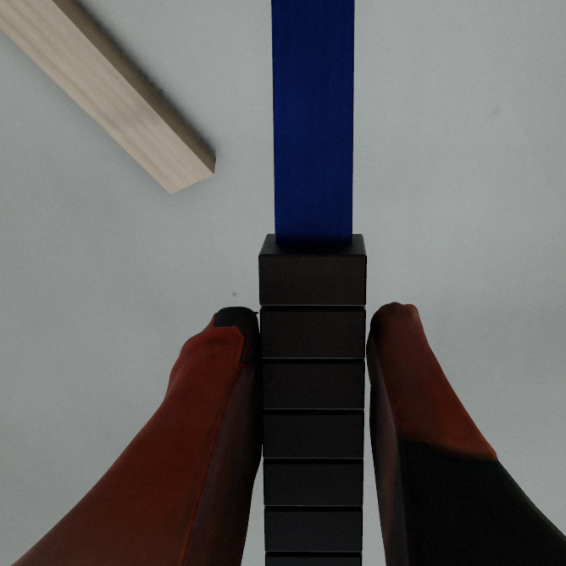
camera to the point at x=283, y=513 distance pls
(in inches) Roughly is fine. Maybe 5 inches.
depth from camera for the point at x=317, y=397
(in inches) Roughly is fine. Roughly 4 inches from the viewpoint.
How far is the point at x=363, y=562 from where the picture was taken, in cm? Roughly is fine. Depth: 56 centimeters.
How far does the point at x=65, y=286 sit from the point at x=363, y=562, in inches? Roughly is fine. Estimated: 15 inches.
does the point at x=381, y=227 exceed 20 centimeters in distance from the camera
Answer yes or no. Yes
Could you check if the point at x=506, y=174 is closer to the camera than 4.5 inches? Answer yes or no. No
